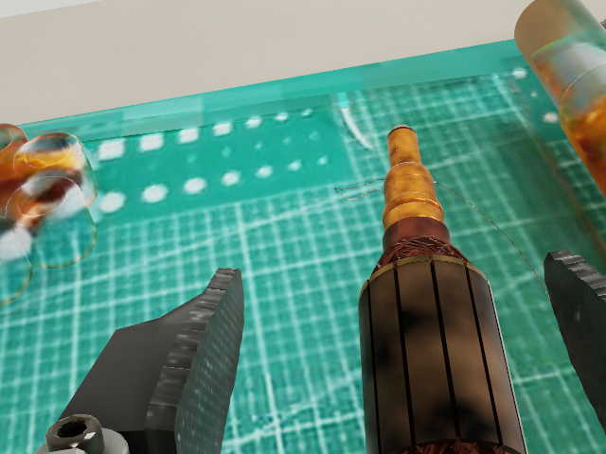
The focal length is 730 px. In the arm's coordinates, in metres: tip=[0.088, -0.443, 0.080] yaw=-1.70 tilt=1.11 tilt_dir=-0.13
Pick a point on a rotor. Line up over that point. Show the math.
Rotor: at (442, 344)
Where the gripper would land: (389, 350)
Gap right in the picture ≈ 0.011 m
Gap up in the picture ≈ -0.001 m
Picture right, in the arm's axes = (cos(yaw), sin(yaw)) = (cos(-1.70), sin(-1.70)) = (-0.129, -0.992)
Picture up, in the arm's axes = (-sin(yaw), cos(yaw)) = (0.992, -0.129)
Move = gap right × picture right + gap up × picture up = 0.011 × (-0.129, -0.992) + (-0.001) × (0.992, -0.129) = (-0.002, -0.011) m
Goal = tip + move = (0.088, -0.443) + (-0.002, -0.011) = (0.086, -0.454) m
Length of the move = √((-0.002)² + (-0.011)²) = 0.011 m
Lined up before the move (within 0.02 m)? 0.011 < 0.02, so yes
